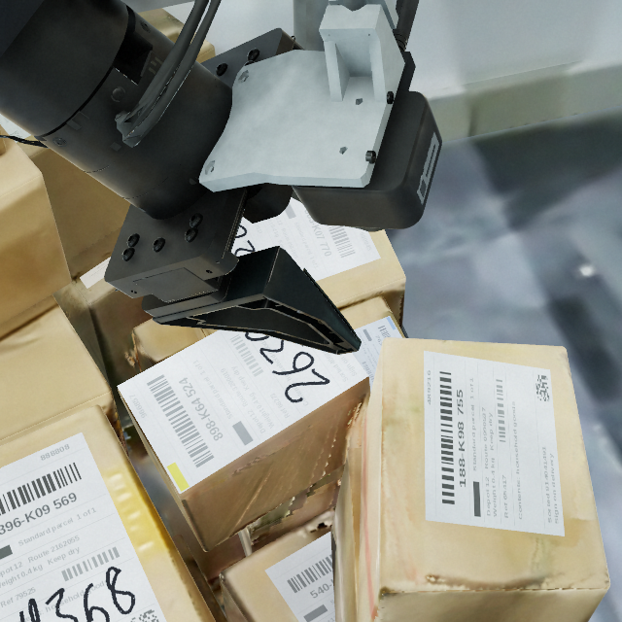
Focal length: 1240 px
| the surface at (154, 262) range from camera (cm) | 44.9 |
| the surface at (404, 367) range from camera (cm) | 63.6 |
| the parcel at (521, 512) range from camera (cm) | 58.8 |
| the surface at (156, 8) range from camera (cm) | 88.3 |
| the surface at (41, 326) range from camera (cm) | 74.2 |
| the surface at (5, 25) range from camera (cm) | 36.9 |
